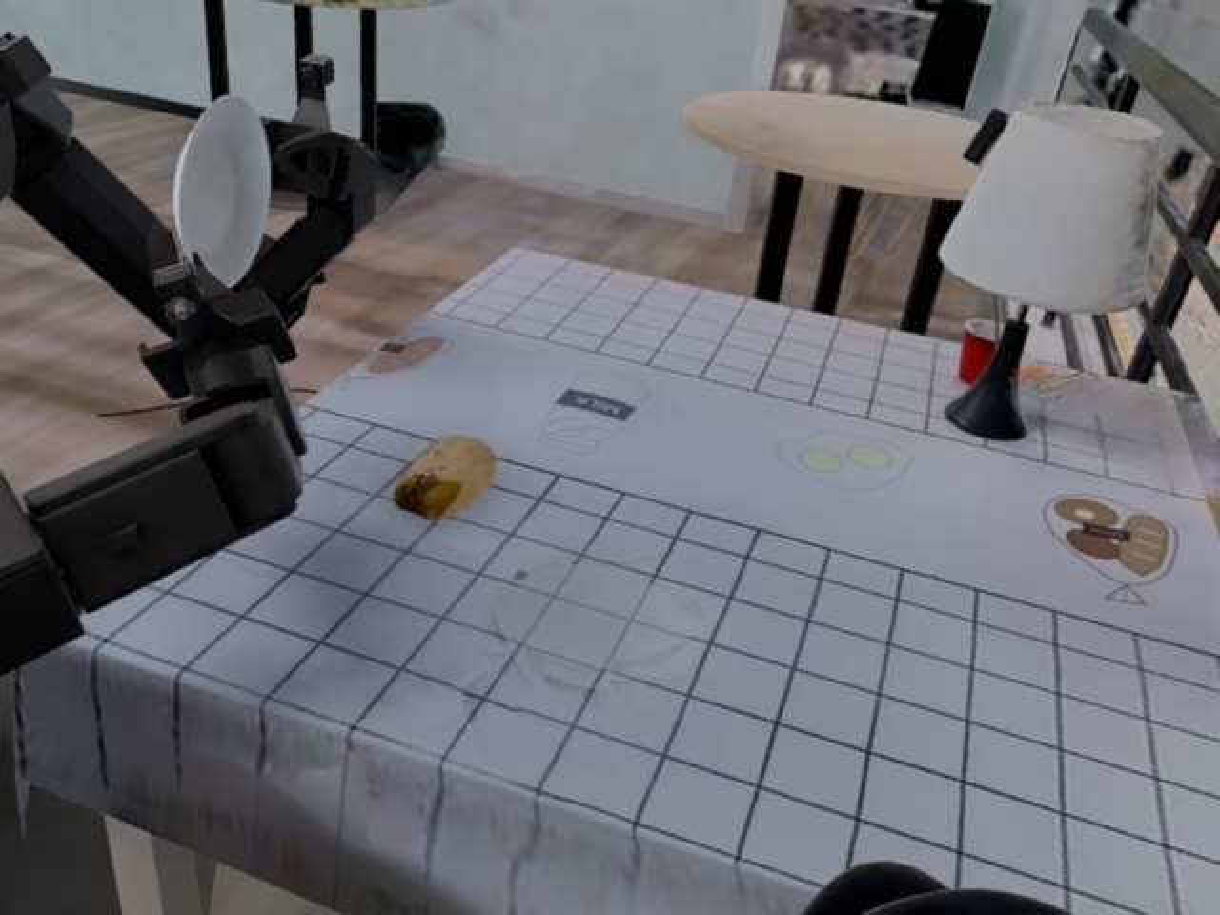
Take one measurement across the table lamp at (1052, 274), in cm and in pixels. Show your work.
Real span ≈ 20.9 cm
Opposite edges: (942, 260), (1145, 287)
Apparent span = √((1145 - 942)² + (287 - 260)²) = 205 px
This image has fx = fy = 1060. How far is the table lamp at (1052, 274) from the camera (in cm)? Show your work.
Depth = focal length × real span / apparent span = 1060 × 20.9 / 205 = 108.1 cm
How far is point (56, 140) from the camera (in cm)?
111.1
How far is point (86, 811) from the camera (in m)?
1.29
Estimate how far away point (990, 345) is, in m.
1.32
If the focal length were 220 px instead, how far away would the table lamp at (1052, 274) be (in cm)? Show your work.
Depth = focal length × real span / apparent span = 220 × 20.9 / 205 = 22.4 cm
